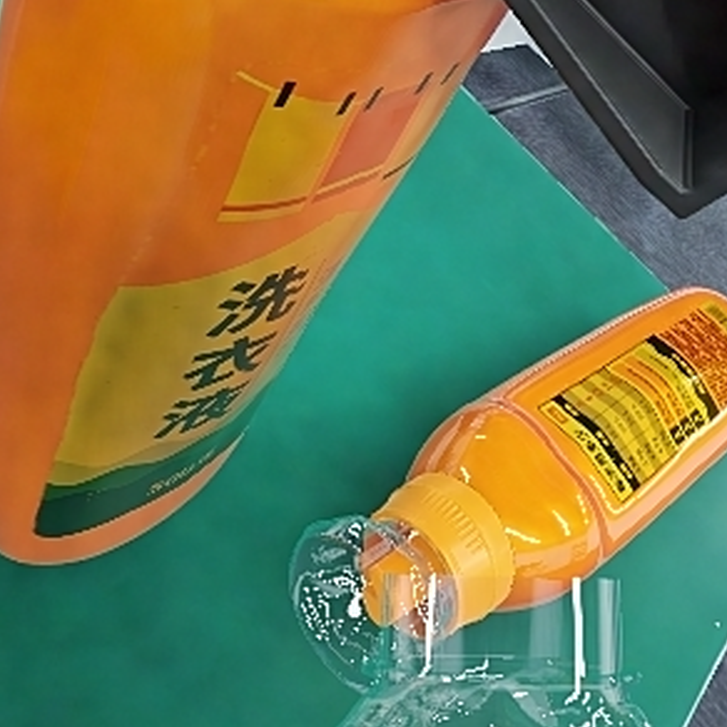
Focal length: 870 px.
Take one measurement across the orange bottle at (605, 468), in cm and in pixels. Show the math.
Actual size ≈ 8.4 cm
Endpoints: (520, 373), (652, 521)
Size in the image = √((652 − 520)² + (521 − 373)²) = 198 px
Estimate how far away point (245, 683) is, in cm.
29.2
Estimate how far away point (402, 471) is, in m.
0.383
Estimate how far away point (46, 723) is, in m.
0.257
